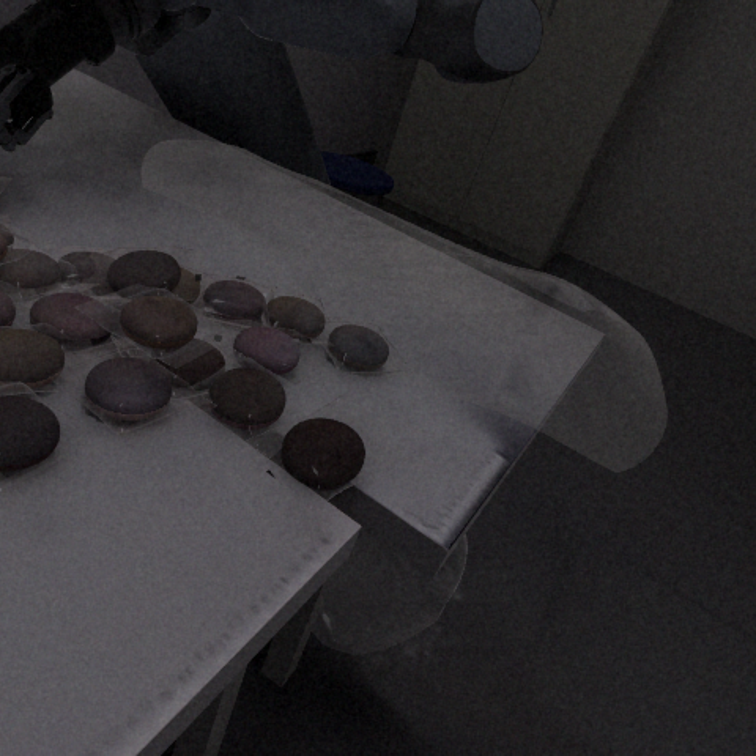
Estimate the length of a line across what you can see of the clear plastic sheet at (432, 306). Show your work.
True size ~ 50.9 cm
Opposite edges: (142, 180), (667, 409)
Apparent size = sqrt((667 - 142)**2 + (409 - 180)**2) = 573 px
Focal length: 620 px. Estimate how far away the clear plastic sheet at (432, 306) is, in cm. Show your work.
Depth = focal length * true size / apparent size = 620 * 50.9 / 573 = 55.1 cm
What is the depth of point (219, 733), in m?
0.72
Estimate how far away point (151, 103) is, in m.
2.03
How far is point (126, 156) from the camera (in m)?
0.67
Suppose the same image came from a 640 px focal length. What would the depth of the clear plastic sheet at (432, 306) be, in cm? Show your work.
Depth = focal length * true size / apparent size = 640 * 50.9 / 573 = 56.9 cm
